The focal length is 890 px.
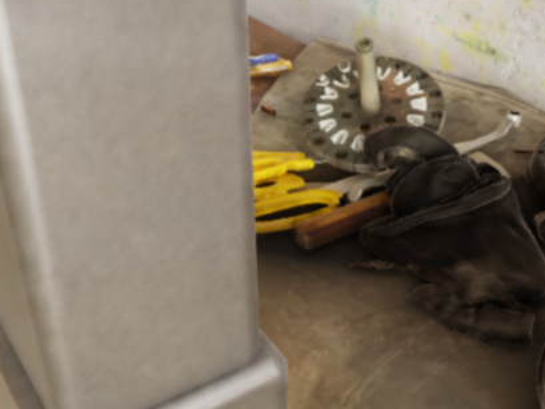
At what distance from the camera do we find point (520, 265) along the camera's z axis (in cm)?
68.8

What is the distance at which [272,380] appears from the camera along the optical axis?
411mm

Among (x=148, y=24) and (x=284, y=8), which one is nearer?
(x=148, y=24)

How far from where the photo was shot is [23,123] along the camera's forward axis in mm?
290

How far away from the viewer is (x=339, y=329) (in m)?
0.656

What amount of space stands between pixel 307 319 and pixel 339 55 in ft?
1.414

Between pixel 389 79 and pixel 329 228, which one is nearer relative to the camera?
pixel 329 228

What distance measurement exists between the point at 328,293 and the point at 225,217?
34.3cm

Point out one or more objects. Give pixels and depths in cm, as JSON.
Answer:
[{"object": "crumpled black cloth", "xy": [427, 217], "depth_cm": 71.6}, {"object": "wooden tool handle", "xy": [359, 212], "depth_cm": 74.3}, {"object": "yellow scissors", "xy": [273, 161], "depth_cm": 80.6}]

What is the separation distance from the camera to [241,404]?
1.331 feet

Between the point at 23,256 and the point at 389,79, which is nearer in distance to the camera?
the point at 23,256

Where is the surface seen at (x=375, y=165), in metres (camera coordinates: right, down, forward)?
(0.089, -0.033, 0.771)

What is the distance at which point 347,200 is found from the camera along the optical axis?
2.523 ft

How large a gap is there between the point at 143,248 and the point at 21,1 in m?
0.110

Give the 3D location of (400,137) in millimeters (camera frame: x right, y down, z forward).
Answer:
(110, -57, 767)

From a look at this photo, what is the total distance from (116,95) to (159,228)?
6.1cm

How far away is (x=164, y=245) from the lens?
347mm

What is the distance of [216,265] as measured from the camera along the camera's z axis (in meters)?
0.368
